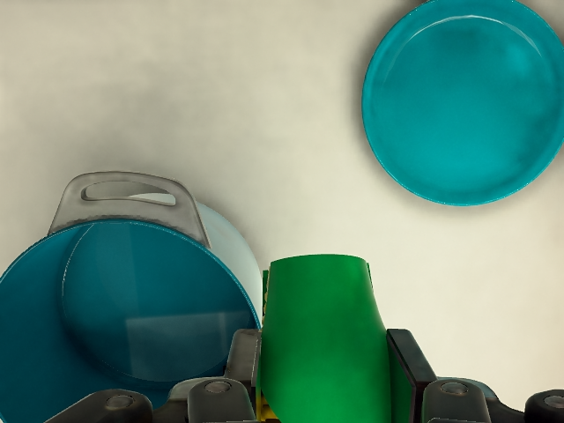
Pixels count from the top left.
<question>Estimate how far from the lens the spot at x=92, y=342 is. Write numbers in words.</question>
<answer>Thirty-four centimetres</answer>
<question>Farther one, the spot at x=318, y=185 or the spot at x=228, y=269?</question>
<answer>The spot at x=318, y=185</answer>
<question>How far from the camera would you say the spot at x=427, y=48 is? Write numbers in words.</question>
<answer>Thirty-one centimetres</answer>
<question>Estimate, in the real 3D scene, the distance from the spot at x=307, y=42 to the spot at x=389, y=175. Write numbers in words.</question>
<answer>Eight centimetres</answer>
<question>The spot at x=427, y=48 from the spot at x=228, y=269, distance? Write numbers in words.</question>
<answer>Fifteen centimetres</answer>
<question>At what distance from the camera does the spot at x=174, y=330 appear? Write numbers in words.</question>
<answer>Thirty-four centimetres</answer>
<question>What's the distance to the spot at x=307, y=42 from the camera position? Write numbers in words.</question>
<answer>Thirty-one centimetres</answer>
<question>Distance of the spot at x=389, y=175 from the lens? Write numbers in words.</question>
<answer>Thirty-two centimetres</answer>
